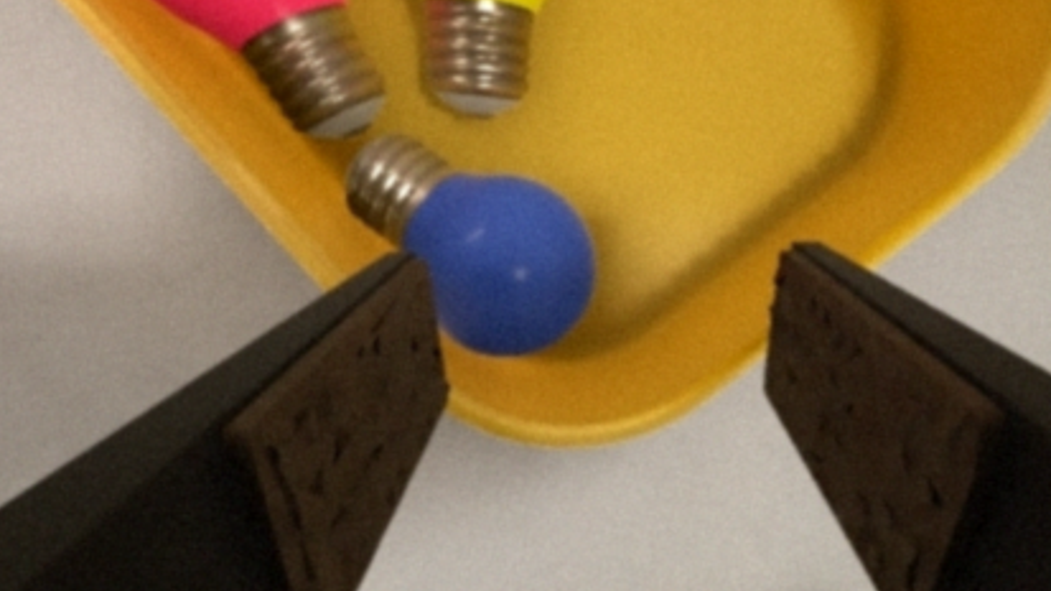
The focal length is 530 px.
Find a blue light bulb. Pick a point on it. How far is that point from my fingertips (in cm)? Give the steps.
Where the fingertips would meet: at (605, 328), depth: about 8.4 cm
Blue light bulb: at (543, 281), depth: about 11.0 cm
Ahead = object depth - fingertip depth = 11.0 - 8.4 = 2.6 cm
Right of the fingertips: about -1.2 cm
Down from the fingertips: about -0.9 cm
Straight-line distance = sqrt(ahead^2 + right^2 + down^2) = sqrt(2.6^2 + (-1.2)^2 + (-0.9)^2) = 3.0 cm
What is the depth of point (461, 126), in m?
0.143
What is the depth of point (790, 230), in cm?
15.1
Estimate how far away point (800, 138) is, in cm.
15.5
